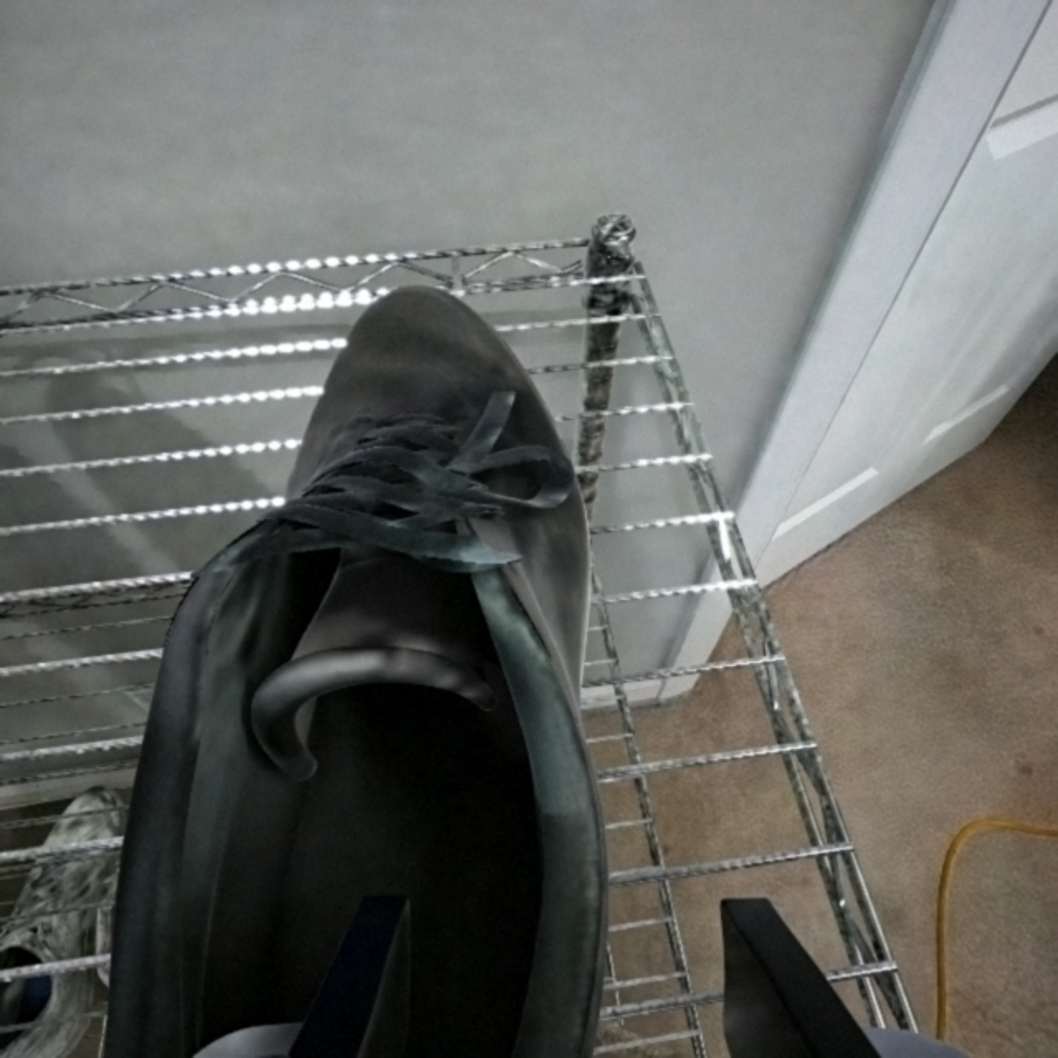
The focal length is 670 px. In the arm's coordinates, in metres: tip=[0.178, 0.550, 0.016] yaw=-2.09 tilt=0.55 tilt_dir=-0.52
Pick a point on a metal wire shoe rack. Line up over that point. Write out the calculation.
Metal wire shoe rack: at (607, 290)
Spot straight below the gripper: (563, 959)
Gap right in the picture ≈ 0.035 m
Gap up in the picture ≈ 0.307 m
Picture right, in the arm's axes = (cos(yaw), sin(yaw)) = (cos(-2.09), sin(-2.09)) = (-0.496, -0.868)
Picture up, in the arm's axes = (-sin(yaw), cos(yaw)) = (0.868, -0.496)
Move = gap right * picture right + gap up * picture up = 0.035 * (-0.496, -0.868) + 0.307 * (0.868, -0.496) = (0.249, -0.183) m
Goal = tip + move = (0.178, 0.550) + (0.249, -0.183) = (0.427, 0.367) m
Length of the move = sqrt(0.249^2 + (-0.183)^2) = 0.309 m
Lined up before moving (within 0.02 m)? 0.309 >= 0.02, so no
